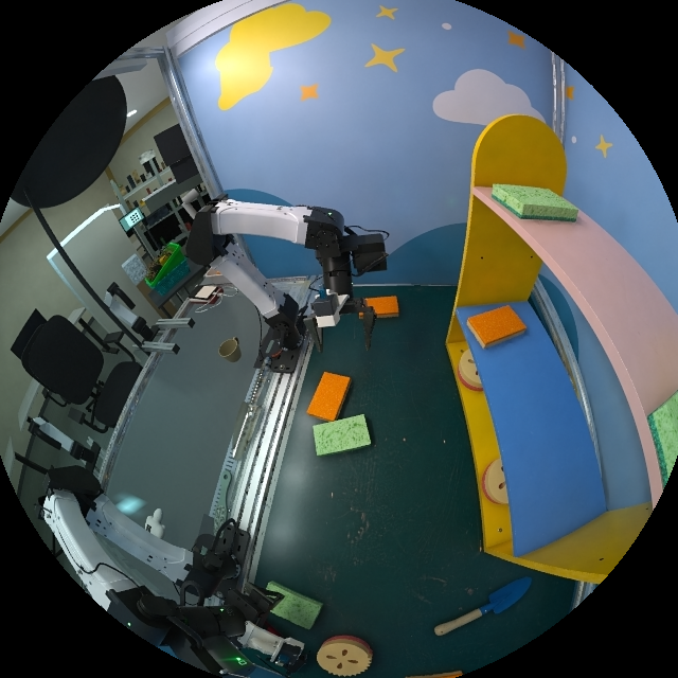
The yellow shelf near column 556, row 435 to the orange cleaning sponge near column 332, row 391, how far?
Around 0.477 meters

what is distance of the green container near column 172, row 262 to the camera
Around 1.377 meters

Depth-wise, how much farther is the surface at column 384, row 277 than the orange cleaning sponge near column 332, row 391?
Around 0.282 meters

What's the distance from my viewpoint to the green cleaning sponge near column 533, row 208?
Around 0.198 meters

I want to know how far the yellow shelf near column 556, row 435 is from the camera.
Around 0.275 meters

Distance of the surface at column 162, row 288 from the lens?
Around 1.392 meters

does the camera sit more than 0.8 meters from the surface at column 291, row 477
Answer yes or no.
No

